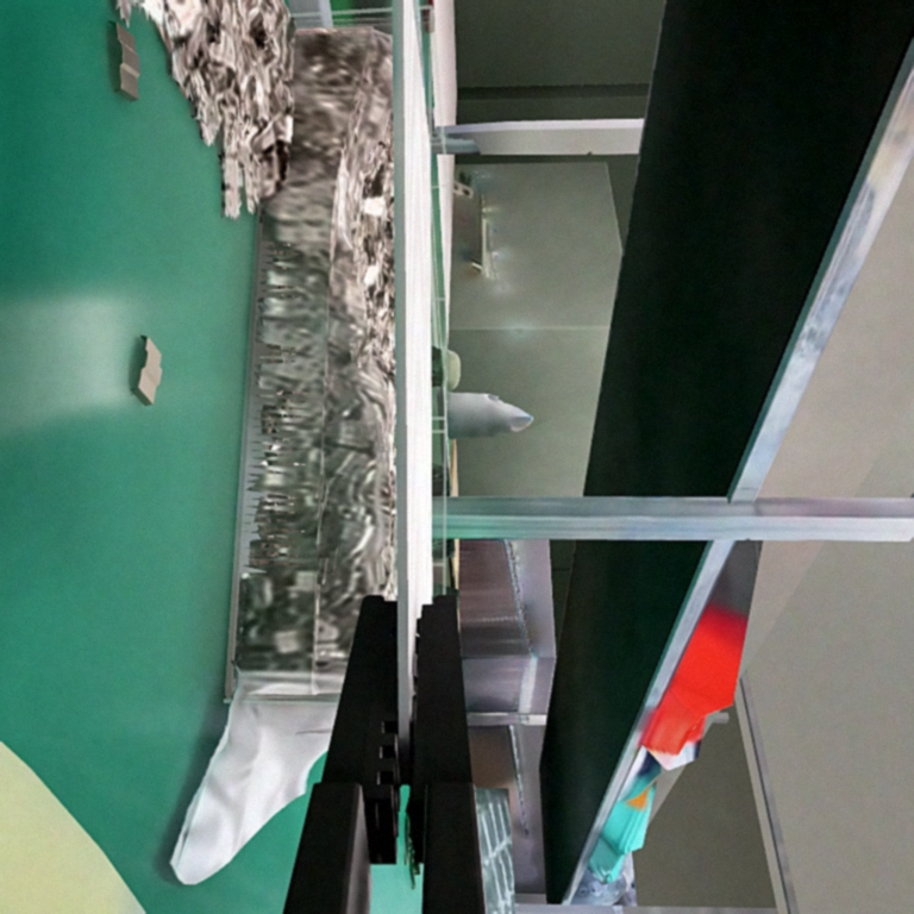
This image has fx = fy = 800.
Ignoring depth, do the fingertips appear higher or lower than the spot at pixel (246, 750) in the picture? The fingertips are higher in the picture.
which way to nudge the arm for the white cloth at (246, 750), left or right Left, I think.
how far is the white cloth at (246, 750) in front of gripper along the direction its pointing About 8.2cm.
